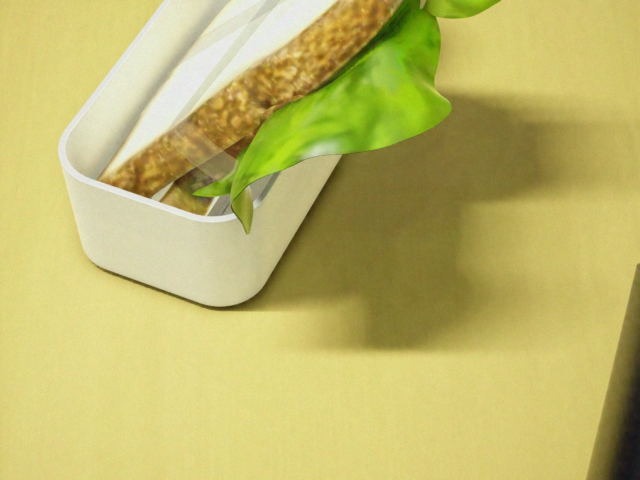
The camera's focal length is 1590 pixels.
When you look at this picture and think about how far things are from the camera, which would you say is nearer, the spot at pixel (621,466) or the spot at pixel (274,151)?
the spot at pixel (621,466)
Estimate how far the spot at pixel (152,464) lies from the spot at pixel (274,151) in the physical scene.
11.3 centimeters
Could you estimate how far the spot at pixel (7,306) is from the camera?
54.7 centimeters
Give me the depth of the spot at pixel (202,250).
51.9 centimeters
